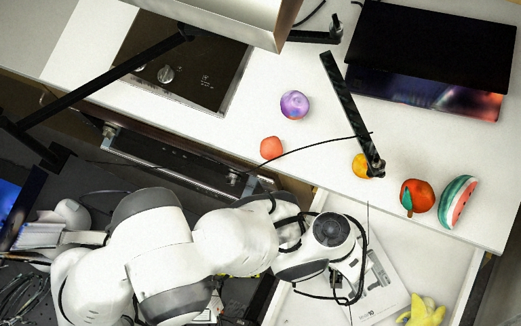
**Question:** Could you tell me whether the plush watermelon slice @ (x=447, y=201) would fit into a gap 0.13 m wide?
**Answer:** yep

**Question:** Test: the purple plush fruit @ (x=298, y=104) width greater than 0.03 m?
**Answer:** yep

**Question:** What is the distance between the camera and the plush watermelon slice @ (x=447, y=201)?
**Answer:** 1.58 m

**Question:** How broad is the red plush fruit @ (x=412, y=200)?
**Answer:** 0.08 m

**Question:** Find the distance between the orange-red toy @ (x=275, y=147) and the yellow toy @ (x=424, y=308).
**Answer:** 0.49 m

